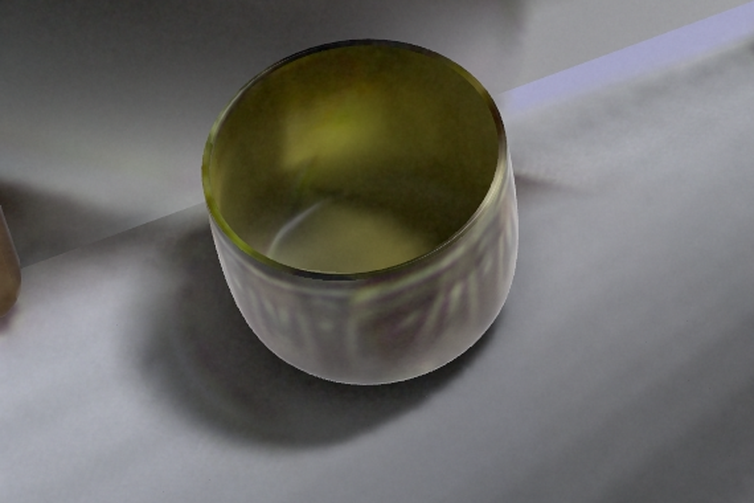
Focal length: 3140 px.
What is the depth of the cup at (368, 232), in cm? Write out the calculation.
True span ≈ 6.1 cm
Edges: (330, 42), (398, 380)
Span in the image = sqrt((398 - 330)^2 + (380 - 42)^2) = 345 px
Depth = focal length * true span / span in the image = 3140 * 6.1 / 345 = 55.5 cm
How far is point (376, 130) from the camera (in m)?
0.569
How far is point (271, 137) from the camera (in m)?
0.561
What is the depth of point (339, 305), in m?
0.526
